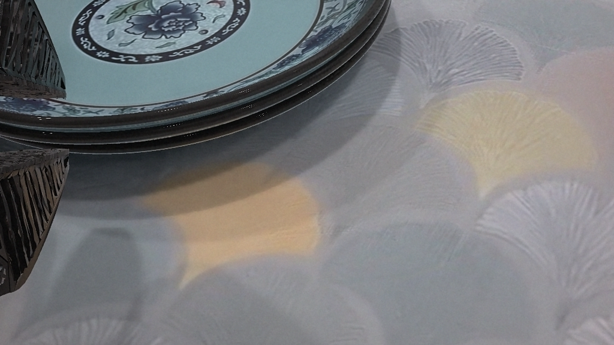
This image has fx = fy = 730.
The spot at (496, 297) — depth? Round it. Tell me briefly.

The depth at the spot at (496, 297) is 0.20 metres.

Of the spot at (313, 334) and the spot at (150, 176), is the latter farther from the camera?

Yes

Looking at this photo, is the spot at (372, 281) farther from the camera than the spot at (577, 85)?

No

